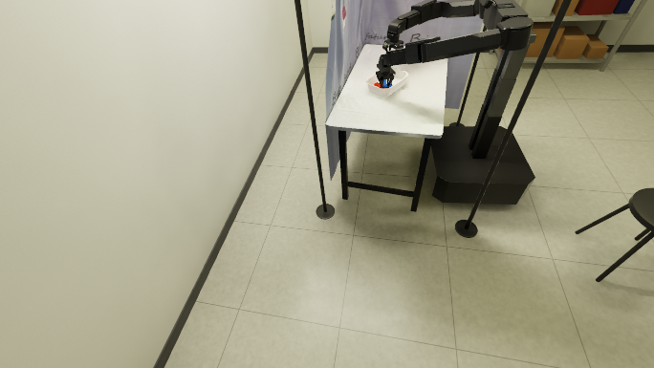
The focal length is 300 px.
Query: What is the Euclidean distance between point column 552, row 146 and the white plastic box seen at column 400, row 75, in m?
Result: 1.52 metres
Query: What is the Euclidean distance between point column 445, row 137 and point column 177, row 223, in m?
Result: 1.93 metres
Query: What is the Euclidean distance between point column 582, row 289 and point column 326, row 246, in m?
Result: 1.47 metres
Query: What is the Euclidean distance between point column 142, row 268 and point column 23, row 102, in m?
Result: 0.83 metres
Query: Looking at this photo, what's the depth of the white plastic box seen at column 400, row 75, in m?
Result: 1.97 metres
Query: Looking at this photo, what's the depth of point column 445, row 137, in m?
Result: 2.32 metres
Query: Give me the range from the camera to point column 177, row 223. Answer in m.
Result: 1.62 metres
Query: Okay, how far behind point column 582, row 289 does point column 552, row 146 sit, in m?
Result: 0.77 metres
